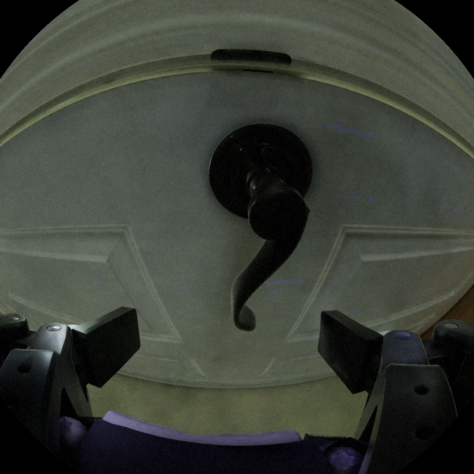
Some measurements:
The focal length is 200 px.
How big is the gap between the gripper tips and the point at (248,358)?
(1) 54.2 centimetres (2) 34.1 centimetres
2
Tell me the gap between the fingertips and the point at (243,231).
(1) 4.7 centimetres (2) 7.5 centimetres (3) 12.0 centimetres (4) 19.1 centimetres
2
Where does the point at (80,232) sit, left or right, with respect to the gripper?
(1) left (2) right
1
Would the point at (80,232) remain out ahead of the end effector after it moves 3 centimetres forward?
(1) No (2) Yes
2
To aim straight at the point at (80,232), how far up or down in the gripper frame should the gripper travel?
(1) 5.3 centimetres down (2) 5.3 centimetres up
2
